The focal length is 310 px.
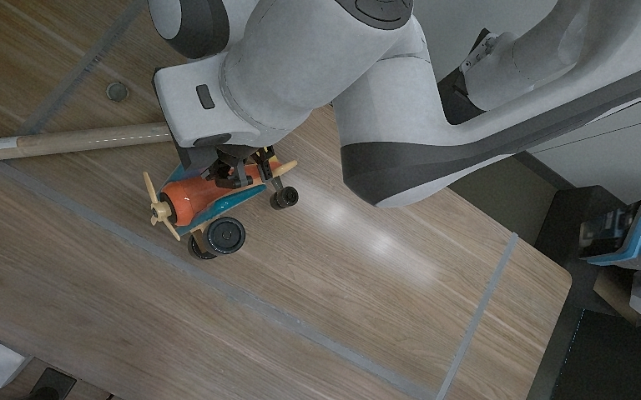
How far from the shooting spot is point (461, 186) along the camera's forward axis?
1794 mm

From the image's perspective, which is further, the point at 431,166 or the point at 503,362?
the point at 503,362

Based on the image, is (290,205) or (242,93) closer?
(242,93)

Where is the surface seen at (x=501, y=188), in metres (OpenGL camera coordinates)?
(1.093, 0.068, -1.853)

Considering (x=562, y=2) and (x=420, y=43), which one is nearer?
(x=420, y=43)

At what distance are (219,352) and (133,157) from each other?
1.416 ft

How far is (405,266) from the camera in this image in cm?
73.1

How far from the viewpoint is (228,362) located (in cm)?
62.4

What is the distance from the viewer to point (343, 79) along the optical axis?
0.699ft

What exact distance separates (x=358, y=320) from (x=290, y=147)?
42.2 centimetres

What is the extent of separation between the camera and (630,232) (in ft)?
4.28

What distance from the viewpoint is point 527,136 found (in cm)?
21.7

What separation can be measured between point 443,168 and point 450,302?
0.62 m

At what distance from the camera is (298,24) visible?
0.18m

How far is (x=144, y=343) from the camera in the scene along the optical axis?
1.951 feet

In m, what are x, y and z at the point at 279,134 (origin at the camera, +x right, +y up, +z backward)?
(-0.039, 0.062, -0.288)

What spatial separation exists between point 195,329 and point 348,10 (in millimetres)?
636
